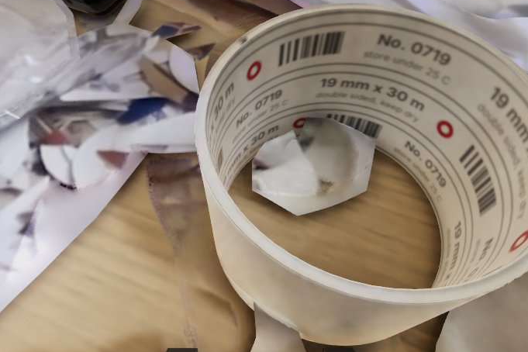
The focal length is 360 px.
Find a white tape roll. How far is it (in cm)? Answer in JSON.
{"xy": [342, 59], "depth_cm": 12.0}
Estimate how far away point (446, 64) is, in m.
0.108
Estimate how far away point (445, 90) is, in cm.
11.3
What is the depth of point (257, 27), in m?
0.100
